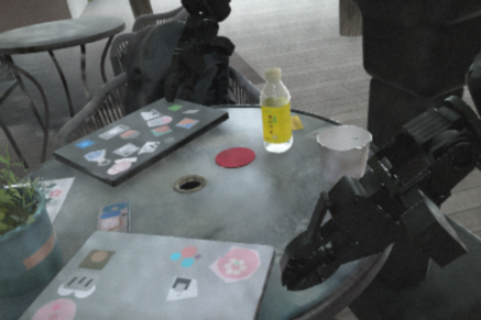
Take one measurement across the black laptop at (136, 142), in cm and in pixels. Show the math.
Physical size: about 35.3 cm
Edges: (79, 171), (209, 107)
Apparent size = sqrt((209 - 79)^2 + (171 - 107)^2) = 145 px
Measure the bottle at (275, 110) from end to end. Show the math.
Physical size: about 14.9 cm
Edges: (274, 81), (277, 153)
Apparent size = sqrt((277 - 274)^2 + (153 - 81)^2) = 72 px
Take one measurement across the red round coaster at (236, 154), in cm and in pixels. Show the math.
Physical size: about 8.6 cm
Edges: (215, 157), (255, 157)
Apparent size = 255 - 215 = 40 px
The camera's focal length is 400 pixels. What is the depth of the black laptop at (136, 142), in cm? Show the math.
Depth = focal length * physical size / apparent size = 400 * 35.3 / 145 = 97.4 cm
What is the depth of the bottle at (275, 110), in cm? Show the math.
Depth = focal length * physical size / apparent size = 400 * 14.9 / 72 = 82.8 cm
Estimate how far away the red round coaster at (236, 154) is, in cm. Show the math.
Depth = focal length * physical size / apparent size = 400 * 8.6 / 40 = 86.0 cm
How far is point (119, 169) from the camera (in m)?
0.819
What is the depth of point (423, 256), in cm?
109.8
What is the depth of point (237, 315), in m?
0.491
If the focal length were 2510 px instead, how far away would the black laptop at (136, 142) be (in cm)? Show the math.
Depth = focal length * physical size / apparent size = 2510 * 35.3 / 145 = 611.1 cm
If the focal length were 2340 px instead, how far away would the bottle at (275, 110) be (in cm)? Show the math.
Depth = focal length * physical size / apparent size = 2340 * 14.9 / 72 = 484.2 cm
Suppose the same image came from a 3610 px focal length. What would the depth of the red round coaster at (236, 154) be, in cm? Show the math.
Depth = focal length * physical size / apparent size = 3610 * 8.6 / 40 = 776.1 cm
